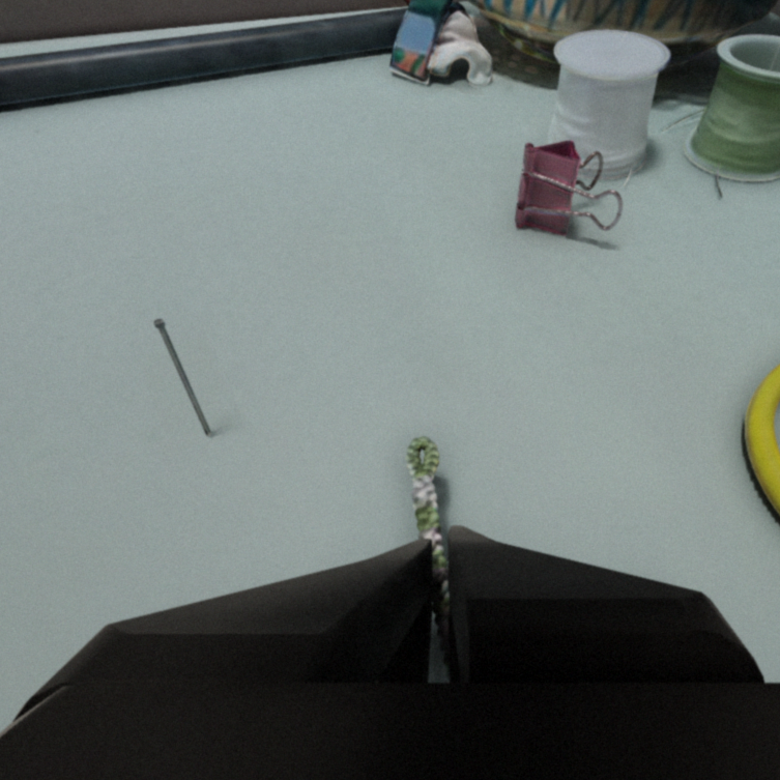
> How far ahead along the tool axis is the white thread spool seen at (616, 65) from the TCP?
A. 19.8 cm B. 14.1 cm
B.
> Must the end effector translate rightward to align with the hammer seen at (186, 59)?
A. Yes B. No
B.
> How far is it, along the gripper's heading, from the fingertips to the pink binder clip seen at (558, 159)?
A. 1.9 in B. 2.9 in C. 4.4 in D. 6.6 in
C.
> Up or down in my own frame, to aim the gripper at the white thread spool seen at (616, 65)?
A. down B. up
B.
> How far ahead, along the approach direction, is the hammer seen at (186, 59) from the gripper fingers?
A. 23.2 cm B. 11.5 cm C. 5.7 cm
A.
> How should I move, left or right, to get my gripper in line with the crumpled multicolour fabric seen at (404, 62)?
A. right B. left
B.
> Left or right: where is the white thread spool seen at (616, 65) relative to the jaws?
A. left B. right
B.
